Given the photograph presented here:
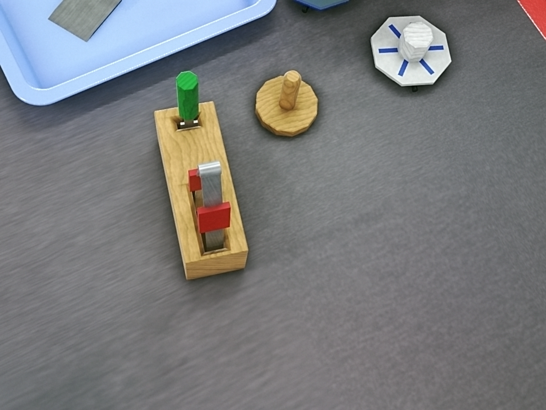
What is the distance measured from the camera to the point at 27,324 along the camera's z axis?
1.964 ft

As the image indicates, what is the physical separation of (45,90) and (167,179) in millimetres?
142

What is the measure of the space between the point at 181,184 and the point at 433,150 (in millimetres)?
250

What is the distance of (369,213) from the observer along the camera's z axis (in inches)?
25.98

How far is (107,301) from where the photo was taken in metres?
0.611

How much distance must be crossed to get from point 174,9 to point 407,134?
10.28 inches

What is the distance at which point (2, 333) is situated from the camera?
0.595 meters

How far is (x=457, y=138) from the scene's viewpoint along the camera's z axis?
695 mm

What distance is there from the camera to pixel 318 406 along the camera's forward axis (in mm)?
597

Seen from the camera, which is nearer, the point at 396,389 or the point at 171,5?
the point at 396,389

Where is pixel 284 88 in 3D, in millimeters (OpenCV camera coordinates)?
(10, -104, 643)

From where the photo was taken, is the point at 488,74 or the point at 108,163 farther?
the point at 488,74

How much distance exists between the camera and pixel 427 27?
68.4 centimetres

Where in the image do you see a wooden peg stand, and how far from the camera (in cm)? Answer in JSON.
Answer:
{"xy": [283, 96], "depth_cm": 65.5}

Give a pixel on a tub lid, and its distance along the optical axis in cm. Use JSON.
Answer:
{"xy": [413, 39], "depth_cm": 67.8}

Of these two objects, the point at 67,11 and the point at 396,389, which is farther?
the point at 67,11

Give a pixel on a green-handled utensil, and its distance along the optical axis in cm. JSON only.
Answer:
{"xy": [187, 112], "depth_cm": 57.6}

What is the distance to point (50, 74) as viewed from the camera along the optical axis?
677 millimetres

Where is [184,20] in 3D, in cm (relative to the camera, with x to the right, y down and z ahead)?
(-8.8, -18.2, 71.1)

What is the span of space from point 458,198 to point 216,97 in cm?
24.8
